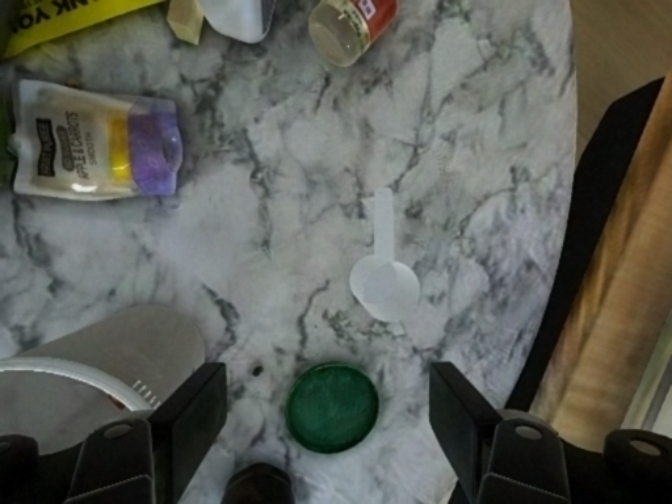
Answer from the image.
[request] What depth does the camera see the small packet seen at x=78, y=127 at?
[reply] ~222 mm.
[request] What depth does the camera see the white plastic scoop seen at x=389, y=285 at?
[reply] ~297 mm.
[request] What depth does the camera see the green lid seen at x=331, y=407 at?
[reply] ~301 mm.
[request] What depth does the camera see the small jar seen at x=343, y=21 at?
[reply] ~223 mm.
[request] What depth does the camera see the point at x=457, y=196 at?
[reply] ~300 mm.
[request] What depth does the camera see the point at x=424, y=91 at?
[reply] ~283 mm.
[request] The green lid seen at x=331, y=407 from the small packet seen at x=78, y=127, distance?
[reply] ~294 mm.
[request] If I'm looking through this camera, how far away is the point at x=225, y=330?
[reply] ~280 mm.
